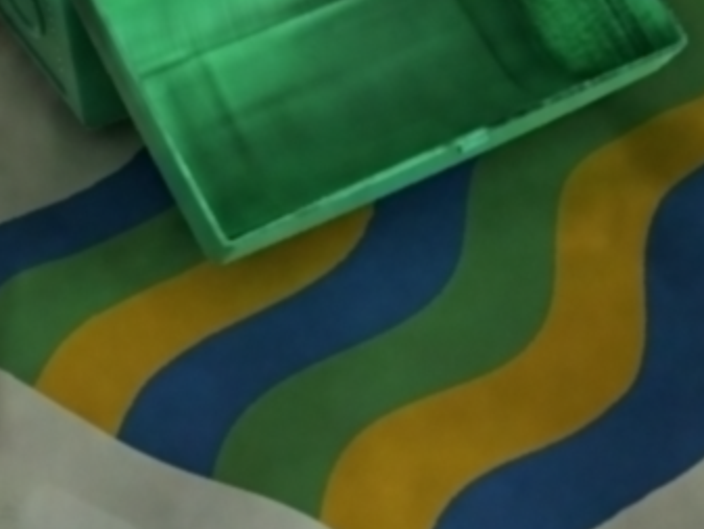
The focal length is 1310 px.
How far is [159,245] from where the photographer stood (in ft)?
1.051

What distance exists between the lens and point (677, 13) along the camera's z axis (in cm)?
38.8

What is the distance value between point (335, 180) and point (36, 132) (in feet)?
0.272

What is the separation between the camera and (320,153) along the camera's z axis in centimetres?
33.4

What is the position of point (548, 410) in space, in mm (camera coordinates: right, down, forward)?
(43, 32, 294)

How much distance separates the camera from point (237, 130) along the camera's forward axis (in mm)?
330

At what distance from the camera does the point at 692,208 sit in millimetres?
334

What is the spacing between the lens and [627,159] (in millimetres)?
351

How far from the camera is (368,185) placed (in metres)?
0.298

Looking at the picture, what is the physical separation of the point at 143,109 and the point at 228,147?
43mm

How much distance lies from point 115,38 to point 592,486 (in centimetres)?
14.1

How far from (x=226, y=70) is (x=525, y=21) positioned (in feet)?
0.288

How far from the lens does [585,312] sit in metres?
0.315

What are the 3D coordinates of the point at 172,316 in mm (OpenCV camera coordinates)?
(-42, 12, 305)

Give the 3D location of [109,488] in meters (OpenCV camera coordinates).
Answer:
(-0.050, 0.046, 0.266)

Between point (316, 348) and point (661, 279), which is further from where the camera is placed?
point (661, 279)

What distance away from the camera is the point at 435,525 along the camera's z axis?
269 millimetres

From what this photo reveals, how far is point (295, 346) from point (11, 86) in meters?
0.119

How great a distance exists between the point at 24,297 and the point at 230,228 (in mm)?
52
